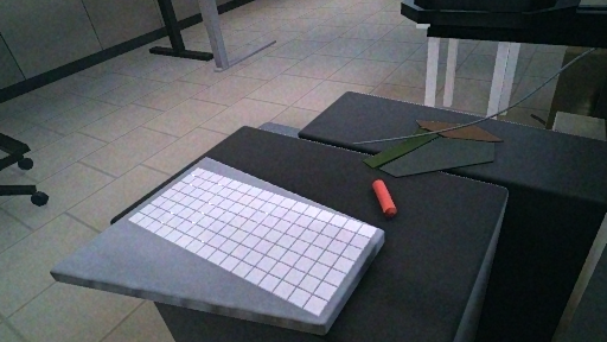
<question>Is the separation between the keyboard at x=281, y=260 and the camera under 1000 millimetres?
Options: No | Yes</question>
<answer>Yes</answer>
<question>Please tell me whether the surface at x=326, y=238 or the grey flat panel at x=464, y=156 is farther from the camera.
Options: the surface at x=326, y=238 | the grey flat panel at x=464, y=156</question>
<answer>the grey flat panel at x=464, y=156</answer>
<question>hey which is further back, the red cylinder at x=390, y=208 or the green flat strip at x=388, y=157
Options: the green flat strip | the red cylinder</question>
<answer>the green flat strip</answer>
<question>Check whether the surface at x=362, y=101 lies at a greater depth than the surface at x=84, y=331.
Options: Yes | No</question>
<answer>No</answer>
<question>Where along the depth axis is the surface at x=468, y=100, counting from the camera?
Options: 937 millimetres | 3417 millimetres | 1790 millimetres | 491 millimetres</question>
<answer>1790 millimetres</answer>
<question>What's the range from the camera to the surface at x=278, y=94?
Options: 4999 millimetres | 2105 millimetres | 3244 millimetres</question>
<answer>2105 millimetres</answer>
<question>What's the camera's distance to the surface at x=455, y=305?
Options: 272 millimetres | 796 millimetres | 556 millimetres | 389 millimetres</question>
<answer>389 millimetres</answer>
